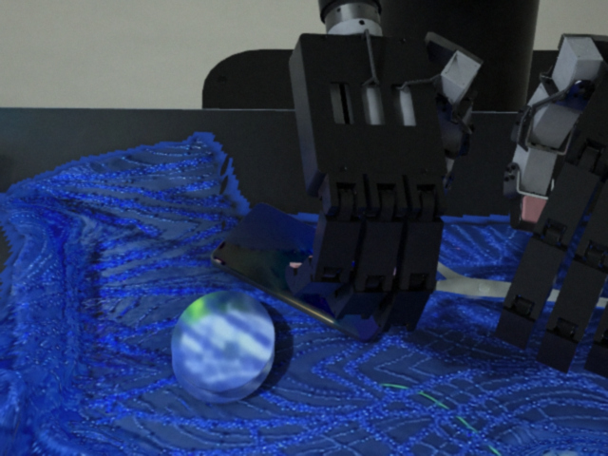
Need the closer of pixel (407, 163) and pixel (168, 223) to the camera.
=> pixel (407, 163)
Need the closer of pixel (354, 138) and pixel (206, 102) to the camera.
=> pixel (354, 138)
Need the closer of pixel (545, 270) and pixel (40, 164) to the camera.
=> pixel (545, 270)
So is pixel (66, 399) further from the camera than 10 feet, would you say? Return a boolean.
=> false
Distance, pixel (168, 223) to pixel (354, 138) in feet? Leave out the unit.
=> 1.1
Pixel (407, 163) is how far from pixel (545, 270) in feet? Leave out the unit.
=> 0.5
